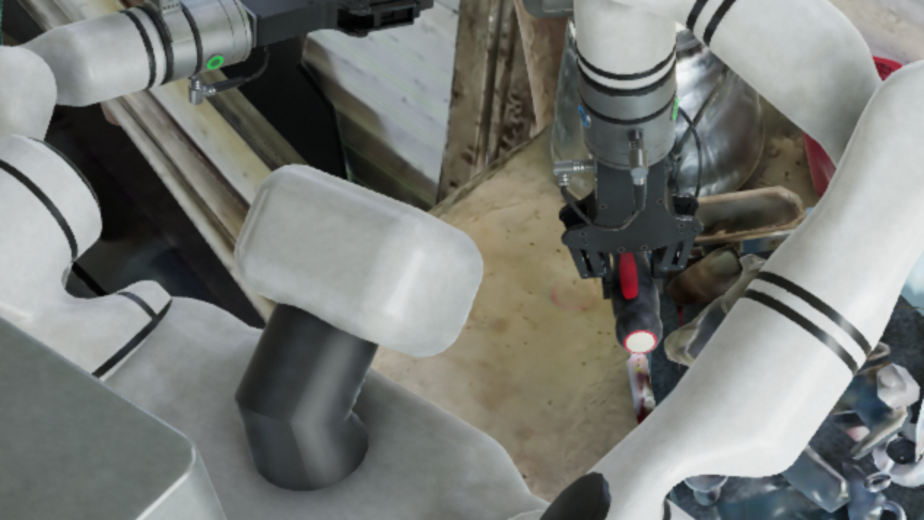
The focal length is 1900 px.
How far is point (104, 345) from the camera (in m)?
1.107
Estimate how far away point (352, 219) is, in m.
1.004
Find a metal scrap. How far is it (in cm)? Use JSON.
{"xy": [882, 393], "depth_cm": 134.4}
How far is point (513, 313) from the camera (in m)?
1.595
